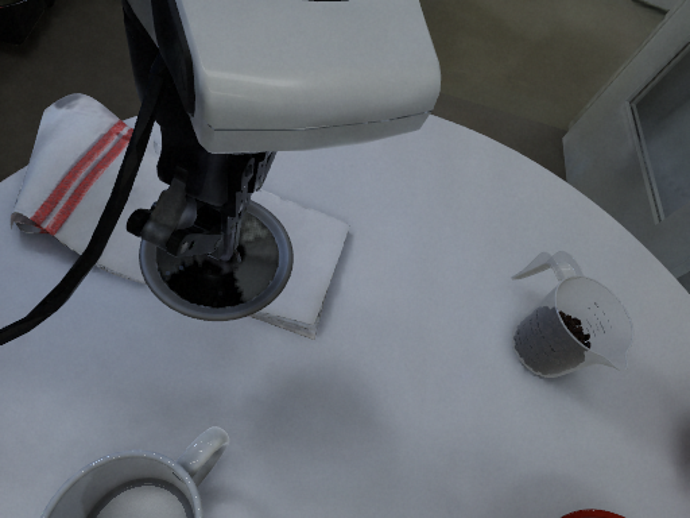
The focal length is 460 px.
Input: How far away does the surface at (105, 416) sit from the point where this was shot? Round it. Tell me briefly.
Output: Depth: 35 centimetres.
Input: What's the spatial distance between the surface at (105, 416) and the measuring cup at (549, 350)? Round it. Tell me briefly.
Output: Around 39 centimetres.
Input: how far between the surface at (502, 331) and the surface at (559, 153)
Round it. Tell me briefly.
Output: Estimated: 174 centimetres.
